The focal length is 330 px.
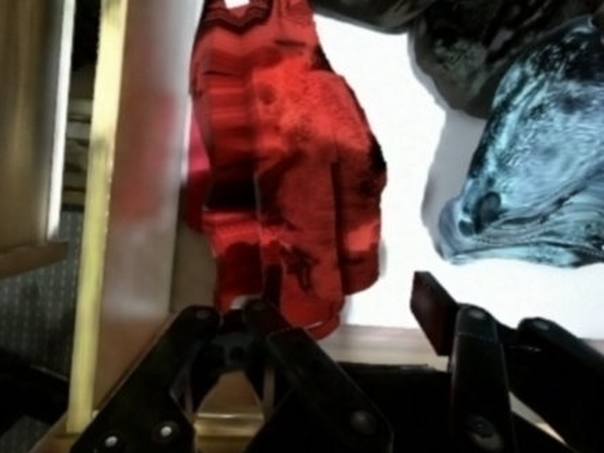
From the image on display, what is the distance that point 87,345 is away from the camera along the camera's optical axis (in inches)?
6.64

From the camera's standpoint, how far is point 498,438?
2.74 inches

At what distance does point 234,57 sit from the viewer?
24.2cm

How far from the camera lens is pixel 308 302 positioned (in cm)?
24.4

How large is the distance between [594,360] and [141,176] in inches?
8.83

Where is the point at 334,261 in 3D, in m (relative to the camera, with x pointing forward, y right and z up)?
(0.229, 0.022, -0.023)

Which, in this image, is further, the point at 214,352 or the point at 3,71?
the point at 3,71

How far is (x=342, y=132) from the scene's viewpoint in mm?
235

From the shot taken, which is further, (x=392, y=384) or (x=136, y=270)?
(x=136, y=270)

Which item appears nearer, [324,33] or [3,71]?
[3,71]

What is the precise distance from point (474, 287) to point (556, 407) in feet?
0.861

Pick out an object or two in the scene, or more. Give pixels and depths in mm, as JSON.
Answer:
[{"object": "red cloth", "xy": [309, 208], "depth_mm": 220}, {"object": "light blue cloth", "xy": [589, 169], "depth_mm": 227}]

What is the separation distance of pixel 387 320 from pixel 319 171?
0.196 m

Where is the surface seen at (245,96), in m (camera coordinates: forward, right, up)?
(0.246, -0.043, 0.099)

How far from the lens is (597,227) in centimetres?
28.4

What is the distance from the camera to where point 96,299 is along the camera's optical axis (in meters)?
0.167

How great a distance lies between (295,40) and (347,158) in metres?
0.101

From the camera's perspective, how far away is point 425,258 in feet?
1.137
